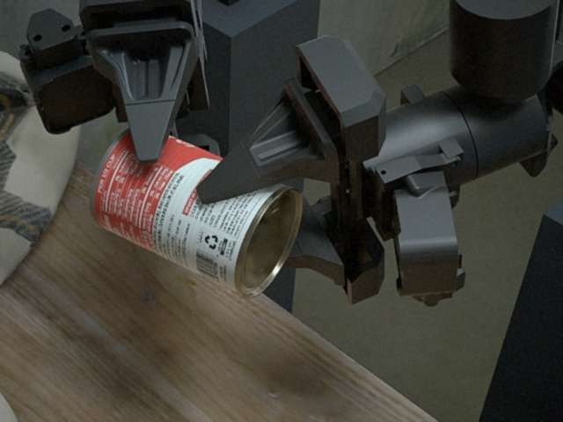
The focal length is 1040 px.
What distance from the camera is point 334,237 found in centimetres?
63.2

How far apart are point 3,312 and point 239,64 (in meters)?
0.41

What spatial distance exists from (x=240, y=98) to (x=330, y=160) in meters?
0.58

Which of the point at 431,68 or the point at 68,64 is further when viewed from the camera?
the point at 431,68

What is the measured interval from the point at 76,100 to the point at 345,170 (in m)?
0.18

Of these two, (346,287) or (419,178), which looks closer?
(419,178)

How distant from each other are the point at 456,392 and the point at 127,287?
3.749 ft

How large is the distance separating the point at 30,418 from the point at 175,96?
10.20 inches

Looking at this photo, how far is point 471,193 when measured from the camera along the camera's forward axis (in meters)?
2.19

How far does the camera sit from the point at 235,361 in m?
0.74

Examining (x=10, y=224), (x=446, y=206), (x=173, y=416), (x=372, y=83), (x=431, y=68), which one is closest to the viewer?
(x=372, y=83)

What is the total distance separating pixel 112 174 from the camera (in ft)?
1.91

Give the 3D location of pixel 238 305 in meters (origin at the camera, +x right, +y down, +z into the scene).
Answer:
(-0.032, 0.070, 0.776)

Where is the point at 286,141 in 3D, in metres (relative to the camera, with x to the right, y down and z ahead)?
(0.003, -0.038, 0.561)

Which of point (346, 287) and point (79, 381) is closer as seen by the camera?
point (346, 287)

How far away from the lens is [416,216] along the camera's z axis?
0.56 metres

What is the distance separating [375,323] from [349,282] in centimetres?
129.6

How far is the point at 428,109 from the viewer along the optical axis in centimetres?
59.3

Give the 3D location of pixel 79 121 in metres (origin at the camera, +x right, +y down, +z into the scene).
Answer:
(-0.130, -0.057, 0.670)

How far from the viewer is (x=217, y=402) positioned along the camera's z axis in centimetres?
71.2

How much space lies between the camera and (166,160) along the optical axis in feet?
1.90

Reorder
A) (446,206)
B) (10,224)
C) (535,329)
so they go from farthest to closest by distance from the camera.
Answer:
(535,329) → (10,224) → (446,206)

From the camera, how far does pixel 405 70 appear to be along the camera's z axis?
250.4 cm
